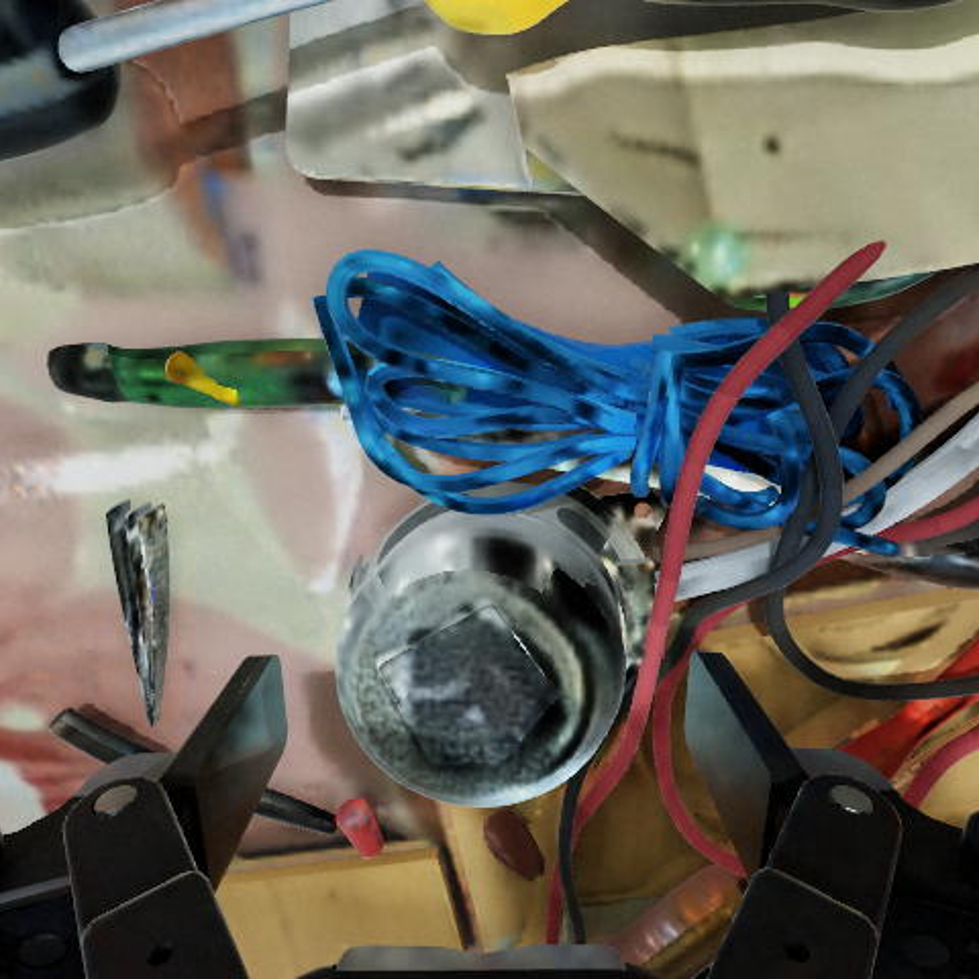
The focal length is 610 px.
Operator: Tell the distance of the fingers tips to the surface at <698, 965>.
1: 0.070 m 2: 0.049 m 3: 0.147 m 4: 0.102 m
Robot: 3: 0.147 m
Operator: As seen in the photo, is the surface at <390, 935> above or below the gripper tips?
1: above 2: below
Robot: 2: below
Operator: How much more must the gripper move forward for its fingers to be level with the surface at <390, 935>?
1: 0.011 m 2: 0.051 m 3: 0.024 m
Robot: 2: 0.051 m
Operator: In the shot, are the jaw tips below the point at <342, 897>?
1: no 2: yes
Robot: 1: no
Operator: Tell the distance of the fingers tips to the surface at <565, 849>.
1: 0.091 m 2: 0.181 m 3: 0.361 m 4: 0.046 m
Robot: 1: 0.091 m
